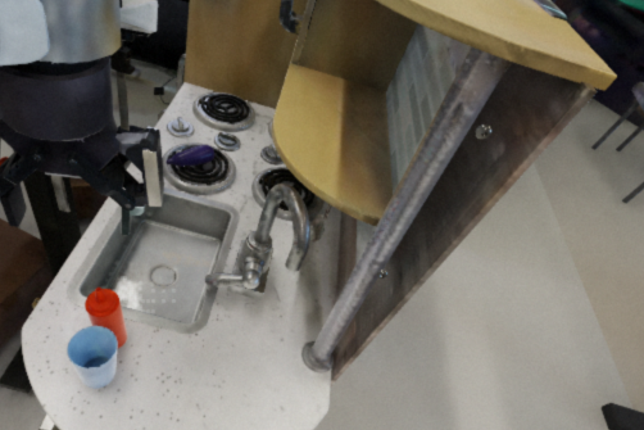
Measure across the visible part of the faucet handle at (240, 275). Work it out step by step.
Actual size ≈ 7.4 cm
Endpoints: (206, 275), (260, 275)
Apparent size = 260 − 206 = 54 px
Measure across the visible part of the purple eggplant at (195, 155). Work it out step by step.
Actual size ≈ 8.1 cm
Endpoints: (168, 160), (214, 152)
Apparent size = √((214 − 168)² + (160 − 152)²) = 47 px
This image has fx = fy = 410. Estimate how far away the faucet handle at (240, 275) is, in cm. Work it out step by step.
Distance from the camera = focal length × actual size / apparent size = 410 × 7.4 / 54 = 56.2 cm
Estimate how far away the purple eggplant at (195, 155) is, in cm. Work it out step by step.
Distance from the camera = focal length × actual size / apparent size = 410 × 8.1 / 47 = 70.7 cm
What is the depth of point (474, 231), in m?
1.73
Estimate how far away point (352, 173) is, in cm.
40.9
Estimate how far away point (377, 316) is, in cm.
42.8
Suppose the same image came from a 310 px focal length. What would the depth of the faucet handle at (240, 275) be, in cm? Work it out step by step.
Distance from the camera = focal length × actual size / apparent size = 310 × 7.4 / 54 = 42.5 cm
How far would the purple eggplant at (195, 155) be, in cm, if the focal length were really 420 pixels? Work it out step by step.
Distance from the camera = focal length × actual size / apparent size = 420 × 8.1 / 47 = 72.4 cm
